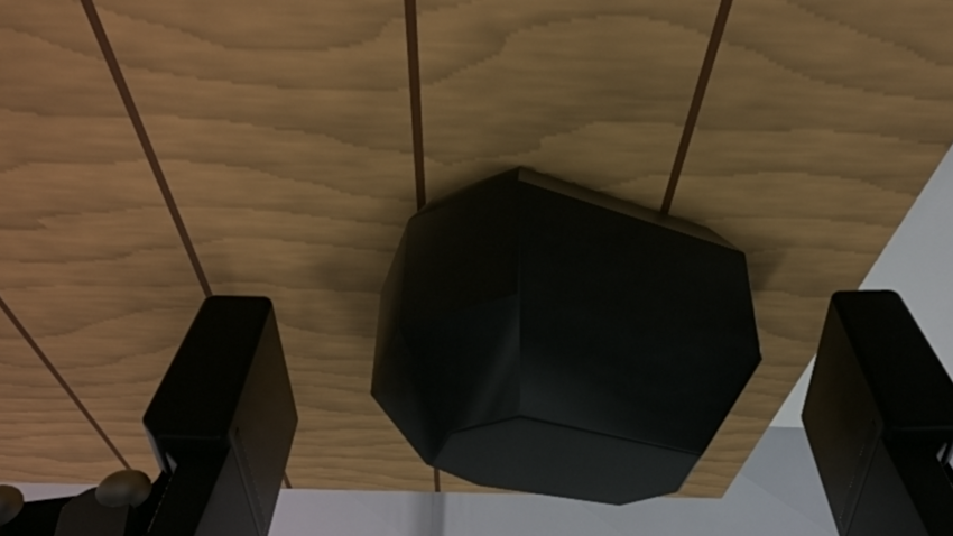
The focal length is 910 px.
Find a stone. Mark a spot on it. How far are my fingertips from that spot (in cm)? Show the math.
Where the fingertips would meet: at (549, 371), depth ≈ 9.8 cm
Stone: at (526, 305), depth ≈ 8.1 cm
Forward = object depth − fingertip depth = 8.1 − 9.8 = -1.7 cm
Right of the fingertips ≈ -0.2 cm
Down from the fingertips ≈ -0.7 cm
Straight-line distance = √(forward² + right² + down²) = √((-1.7)² + (-0.2)² + (-0.7)²) = 1.8 cm
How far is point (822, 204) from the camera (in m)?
0.10
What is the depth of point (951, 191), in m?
0.29
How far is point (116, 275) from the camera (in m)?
0.11
